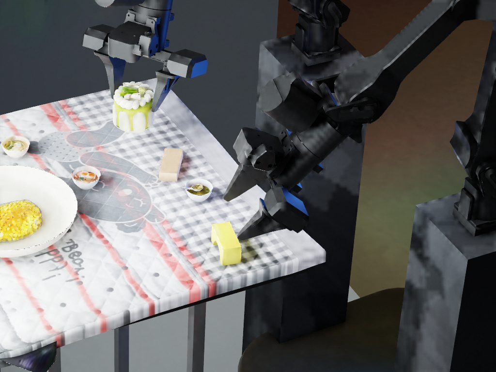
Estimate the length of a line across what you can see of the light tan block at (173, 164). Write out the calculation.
Physical size ≈ 2.9 cm
Edge pixels: (161, 162), (180, 166)
Apparent size = √((180 - 161)² + (166 - 162)²) = 19 px
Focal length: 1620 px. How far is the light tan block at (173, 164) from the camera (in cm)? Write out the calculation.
Depth = focal length · physical size / apparent size = 1620 · 2.9 / 19 = 247.3 cm
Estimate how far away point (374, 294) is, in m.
3.116
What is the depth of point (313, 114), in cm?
215.9
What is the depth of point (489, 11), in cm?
211.7
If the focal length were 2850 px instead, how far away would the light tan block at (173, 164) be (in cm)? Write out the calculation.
Depth = focal length · physical size / apparent size = 2850 · 2.9 / 19 = 435.0 cm
